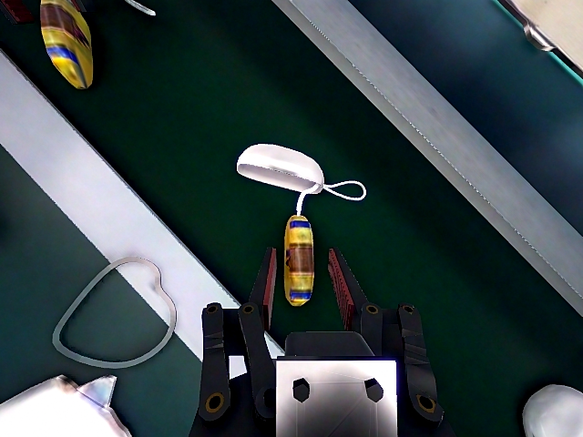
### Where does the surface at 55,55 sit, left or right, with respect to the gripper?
Should be left.

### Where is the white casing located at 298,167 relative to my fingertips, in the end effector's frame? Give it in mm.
In the gripper's own frame, the offset from the fingertips to the white casing located at 298,167 is 3 millimetres to the left, 75 millimetres up and 54 millimetres forward.

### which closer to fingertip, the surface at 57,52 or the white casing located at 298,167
Closest is the white casing located at 298,167.

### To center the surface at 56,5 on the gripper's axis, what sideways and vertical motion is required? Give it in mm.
228 millimetres to the left and 218 millimetres up, roughly.

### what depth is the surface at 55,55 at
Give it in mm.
Roughly 195 millimetres.

